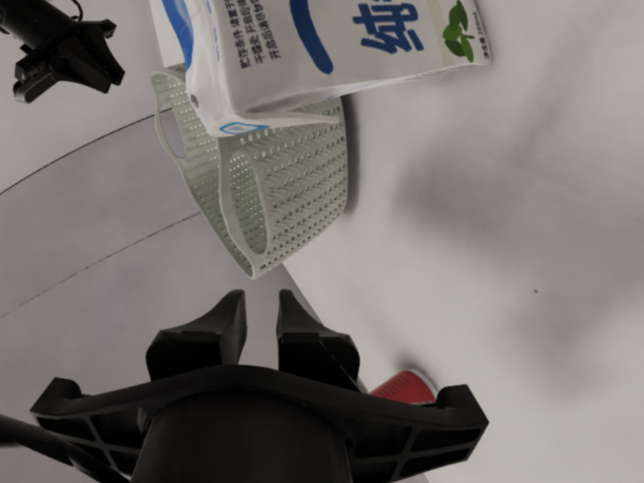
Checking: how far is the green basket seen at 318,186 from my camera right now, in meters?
0.21
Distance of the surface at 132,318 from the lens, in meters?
0.42
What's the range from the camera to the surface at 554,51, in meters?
0.08
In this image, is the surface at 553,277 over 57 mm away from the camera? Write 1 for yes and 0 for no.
1
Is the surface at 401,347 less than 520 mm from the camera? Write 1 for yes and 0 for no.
1
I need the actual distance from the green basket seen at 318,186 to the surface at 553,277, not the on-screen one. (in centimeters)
14
